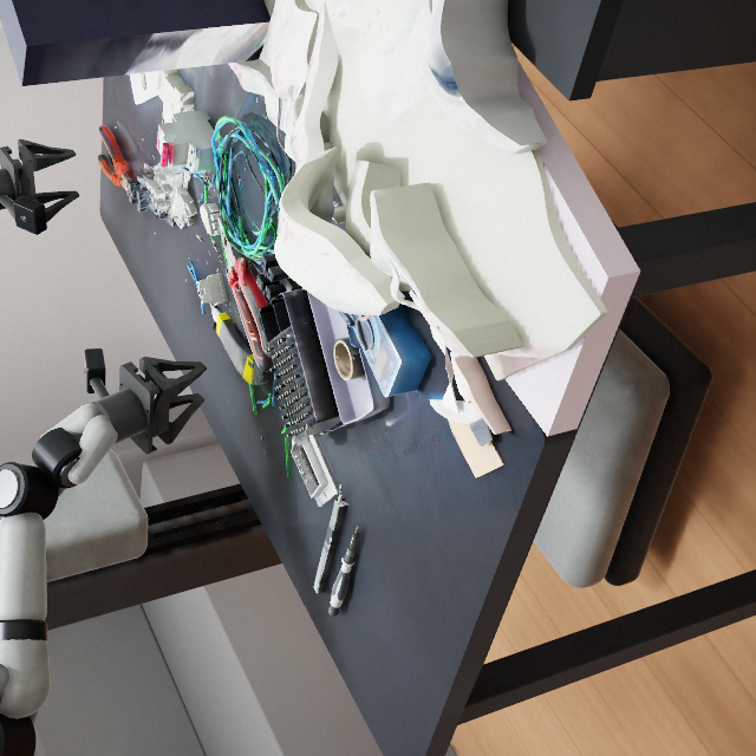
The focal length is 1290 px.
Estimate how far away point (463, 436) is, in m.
1.19
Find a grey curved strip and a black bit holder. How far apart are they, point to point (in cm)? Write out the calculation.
Grey curved strip: at (495, 112), depth ≈ 97.5 cm
Black bit holder: at (280, 325), depth ≈ 142.3 cm
Difference across the image ≈ 24.3 cm
Depth difference = 142.3 − 97.5 = 44.8 cm
Distance = √(difference across the image² + depth difference²) = √(24.3² + 44.8²) = 51.0 cm
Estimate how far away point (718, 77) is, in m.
1.93
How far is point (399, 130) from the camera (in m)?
1.16
